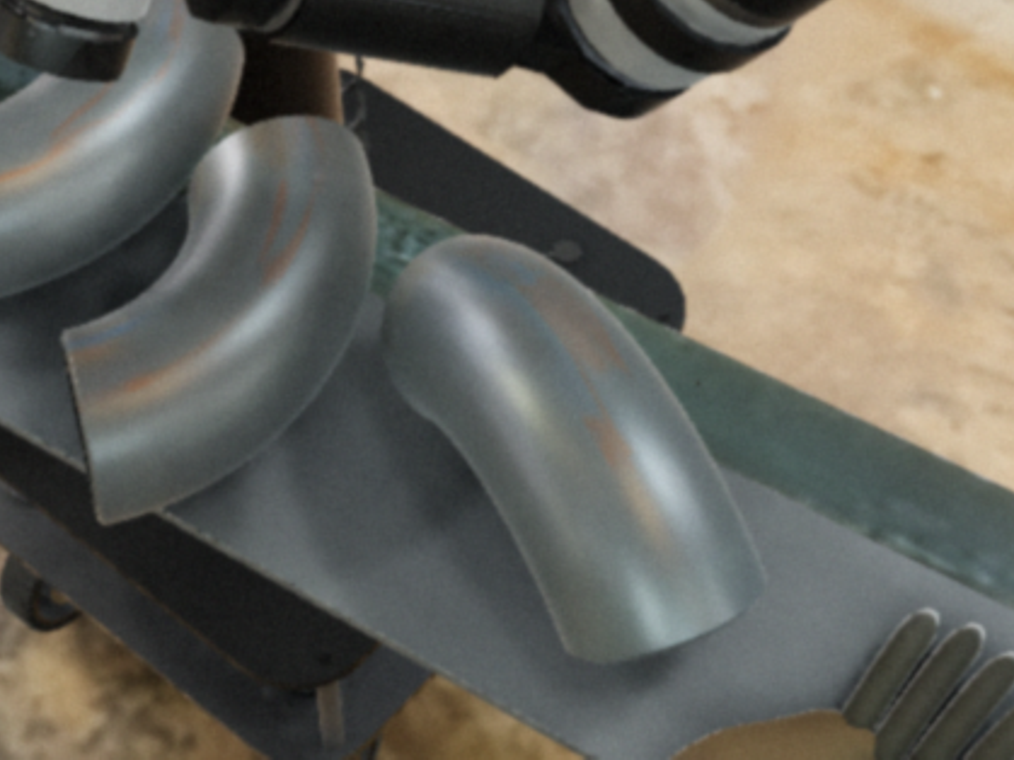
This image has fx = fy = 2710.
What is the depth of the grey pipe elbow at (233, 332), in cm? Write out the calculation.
Actual size ≈ 10.8 cm
Edge pixels: (162, 276), (312, 396)
Size in the image = √((312 - 162)² + (396 - 276)²) = 192 px
Depth = focal length × actual size / size in the image = 2710 × 10.8 / 192 = 152.4 cm
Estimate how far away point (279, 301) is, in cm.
150.6
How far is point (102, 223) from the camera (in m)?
1.608
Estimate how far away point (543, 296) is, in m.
1.455
